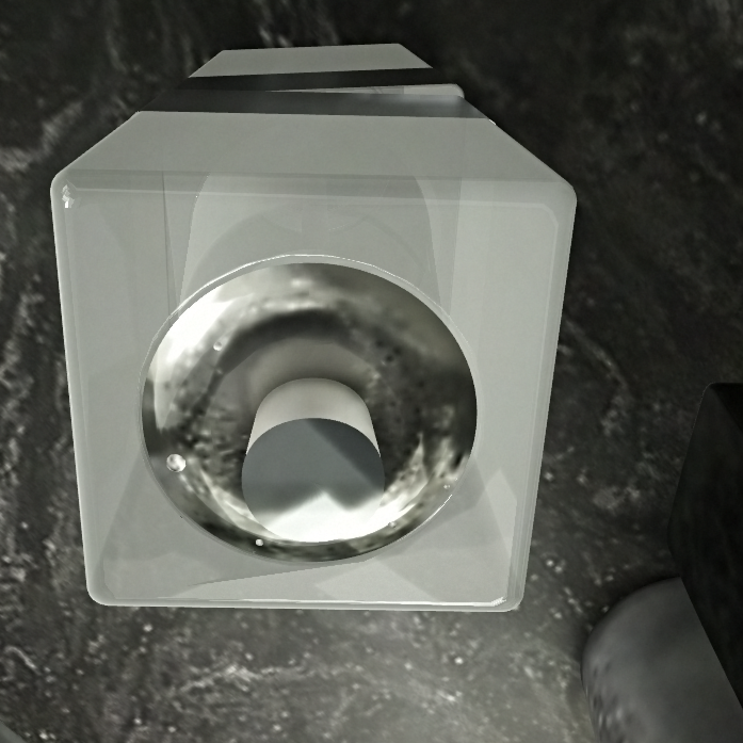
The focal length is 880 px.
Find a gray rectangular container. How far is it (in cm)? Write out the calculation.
Position in the image: (370, 232)
Endpoints: (61, 321), (559, 329)
Span in the image = sqrt((559 - 61)**2 + (329 - 321)**2) = 498 px
Actual span ~ 4.4 cm
Distance = focal length * actual span / span in the image = 880 * 4.4 / 498 = 7.8 cm
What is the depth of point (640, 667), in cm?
24.5
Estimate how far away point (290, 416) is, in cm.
7.1
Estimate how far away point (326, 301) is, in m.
0.076
